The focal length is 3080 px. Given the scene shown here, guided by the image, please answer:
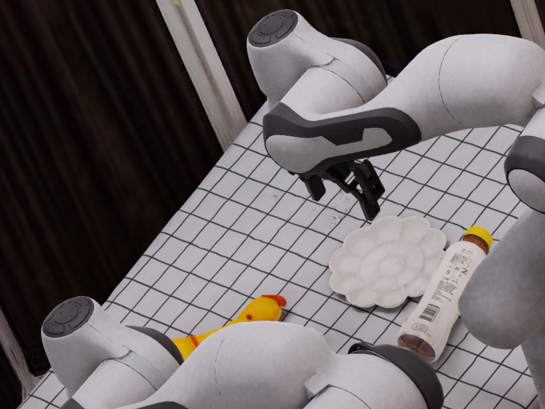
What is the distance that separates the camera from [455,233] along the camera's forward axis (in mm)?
4398

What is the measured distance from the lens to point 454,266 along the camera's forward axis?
167.77 inches

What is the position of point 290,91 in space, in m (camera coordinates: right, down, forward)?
(0.023, -0.139, 3.796)

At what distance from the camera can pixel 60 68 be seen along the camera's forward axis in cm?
472.4

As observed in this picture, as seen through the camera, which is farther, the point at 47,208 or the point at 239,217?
the point at 47,208

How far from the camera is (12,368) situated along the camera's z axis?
5141 millimetres

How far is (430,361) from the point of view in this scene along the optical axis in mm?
4219

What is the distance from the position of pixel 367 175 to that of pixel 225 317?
1.738 ft

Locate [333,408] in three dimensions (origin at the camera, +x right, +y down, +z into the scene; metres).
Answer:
(0.065, 0.219, 3.300)

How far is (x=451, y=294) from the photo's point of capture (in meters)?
4.240

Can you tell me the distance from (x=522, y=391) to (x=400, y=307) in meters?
0.259

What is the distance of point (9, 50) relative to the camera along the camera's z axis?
4693mm

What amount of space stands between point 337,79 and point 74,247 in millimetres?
1305

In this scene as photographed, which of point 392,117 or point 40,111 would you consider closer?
point 392,117

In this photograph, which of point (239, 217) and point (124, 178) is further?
point (124, 178)

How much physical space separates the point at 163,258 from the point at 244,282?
15.0cm

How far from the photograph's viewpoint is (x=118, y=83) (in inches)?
186.73
